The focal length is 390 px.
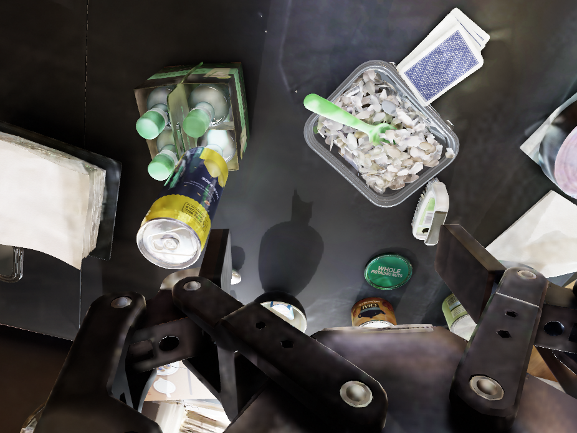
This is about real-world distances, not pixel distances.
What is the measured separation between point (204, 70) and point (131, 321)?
18.25 inches

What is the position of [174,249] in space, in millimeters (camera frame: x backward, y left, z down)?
(-333, 97, 28)

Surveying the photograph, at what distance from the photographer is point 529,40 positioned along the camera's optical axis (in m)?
0.50

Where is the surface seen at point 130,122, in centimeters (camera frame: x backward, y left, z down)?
(-59.4, 24.1, -14.3)

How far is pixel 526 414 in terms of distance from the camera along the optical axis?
0.08m

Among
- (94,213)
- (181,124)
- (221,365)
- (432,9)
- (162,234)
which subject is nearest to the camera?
(221,365)

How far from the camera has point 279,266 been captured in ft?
2.42

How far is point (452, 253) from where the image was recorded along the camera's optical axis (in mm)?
149

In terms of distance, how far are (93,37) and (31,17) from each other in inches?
3.23

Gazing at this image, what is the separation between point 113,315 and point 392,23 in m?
0.52

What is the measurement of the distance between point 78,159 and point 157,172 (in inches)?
8.47

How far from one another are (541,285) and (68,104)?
2.126 feet

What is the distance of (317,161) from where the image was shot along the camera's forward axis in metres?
0.61

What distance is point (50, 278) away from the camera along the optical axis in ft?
2.58

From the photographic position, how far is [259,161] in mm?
619

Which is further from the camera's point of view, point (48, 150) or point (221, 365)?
point (48, 150)

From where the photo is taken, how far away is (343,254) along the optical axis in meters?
0.71

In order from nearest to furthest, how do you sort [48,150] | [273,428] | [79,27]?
[273,428]
[79,27]
[48,150]

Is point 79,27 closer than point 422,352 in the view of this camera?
No

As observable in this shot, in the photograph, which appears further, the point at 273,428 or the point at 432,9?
the point at 432,9

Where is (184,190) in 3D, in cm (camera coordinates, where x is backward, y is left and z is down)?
(-35.2, 9.4, -2.4)

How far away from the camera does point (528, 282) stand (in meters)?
0.11

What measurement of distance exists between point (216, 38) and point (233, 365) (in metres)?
0.52
